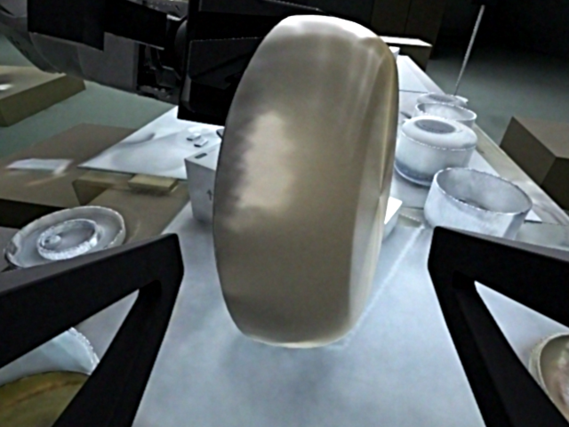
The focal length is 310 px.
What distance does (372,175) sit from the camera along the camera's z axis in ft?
0.337

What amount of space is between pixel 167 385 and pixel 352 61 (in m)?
0.309

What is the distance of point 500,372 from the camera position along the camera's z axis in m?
0.063

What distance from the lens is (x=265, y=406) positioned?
276mm

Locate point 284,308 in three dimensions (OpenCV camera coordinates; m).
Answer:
(0.000, 0.028, 0.092)

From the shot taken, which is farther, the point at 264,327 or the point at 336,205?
the point at 264,327

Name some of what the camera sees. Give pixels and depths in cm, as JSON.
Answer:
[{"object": "yellow-tan rectangular block", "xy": [157, 186], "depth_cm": 55.5}, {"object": "squat white cylinder", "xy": [460, 139], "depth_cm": 53.2}]

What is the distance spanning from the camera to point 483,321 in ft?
0.228

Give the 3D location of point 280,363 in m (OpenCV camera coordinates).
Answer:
(-0.003, 0.144, 0.307)

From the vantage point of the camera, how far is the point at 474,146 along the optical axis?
0.546 metres

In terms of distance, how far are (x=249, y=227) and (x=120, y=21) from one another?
6.72 inches

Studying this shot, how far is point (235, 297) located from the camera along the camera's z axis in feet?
0.312

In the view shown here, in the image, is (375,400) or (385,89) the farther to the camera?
(375,400)

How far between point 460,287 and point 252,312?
59mm

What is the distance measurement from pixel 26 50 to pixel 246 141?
0.648 meters

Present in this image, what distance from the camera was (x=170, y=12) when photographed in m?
0.292

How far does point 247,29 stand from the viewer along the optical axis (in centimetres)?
17.4

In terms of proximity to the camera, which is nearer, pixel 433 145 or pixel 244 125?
pixel 244 125
